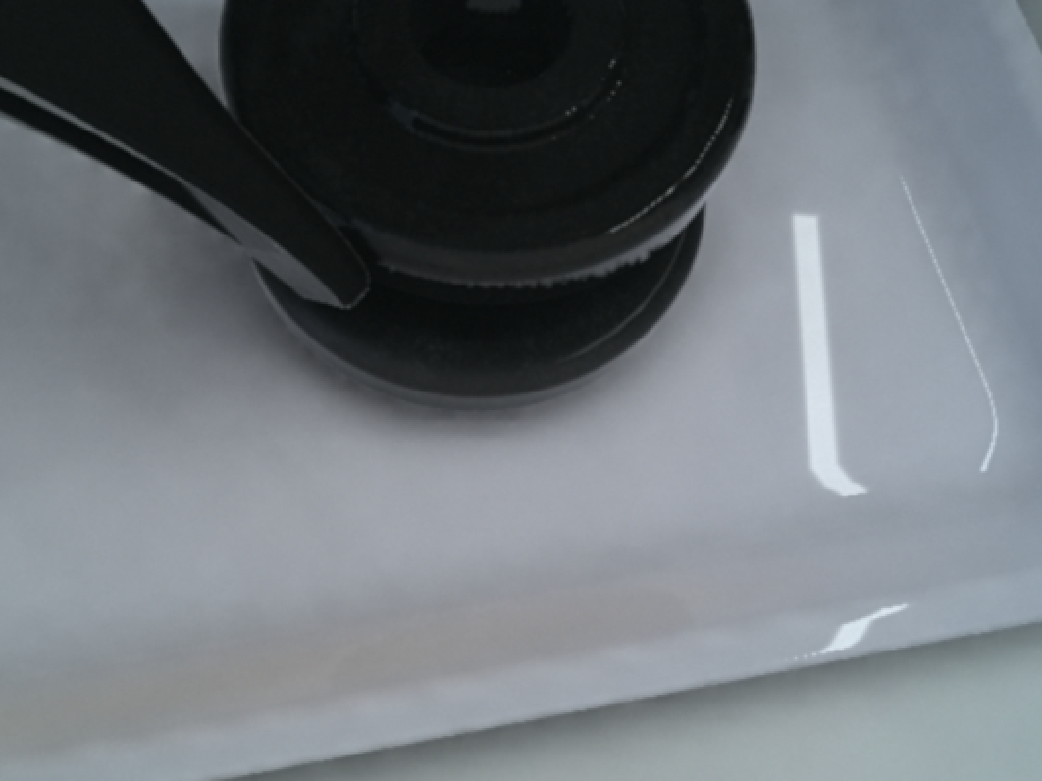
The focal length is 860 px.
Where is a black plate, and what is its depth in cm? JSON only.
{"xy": [630, 0], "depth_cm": 15.3}
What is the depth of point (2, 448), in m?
0.162
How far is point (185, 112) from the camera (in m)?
0.112
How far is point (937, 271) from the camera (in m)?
0.188
